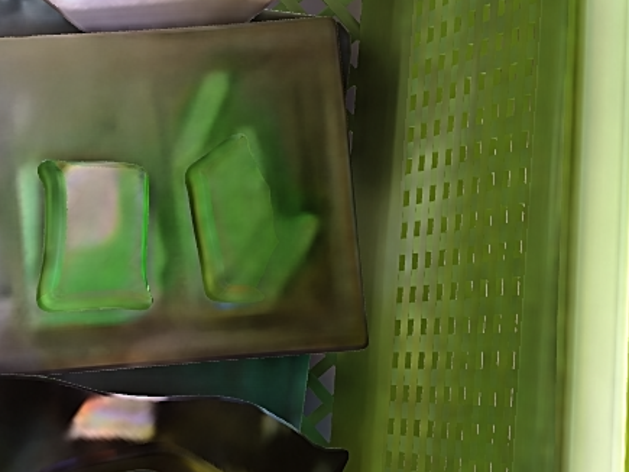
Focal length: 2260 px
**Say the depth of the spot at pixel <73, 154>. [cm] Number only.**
64.2

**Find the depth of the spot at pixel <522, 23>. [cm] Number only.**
57.9

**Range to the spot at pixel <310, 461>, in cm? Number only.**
64.6

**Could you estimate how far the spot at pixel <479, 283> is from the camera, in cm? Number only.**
59.1

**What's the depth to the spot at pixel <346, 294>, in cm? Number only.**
64.2

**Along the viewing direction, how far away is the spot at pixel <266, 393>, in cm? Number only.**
64.7

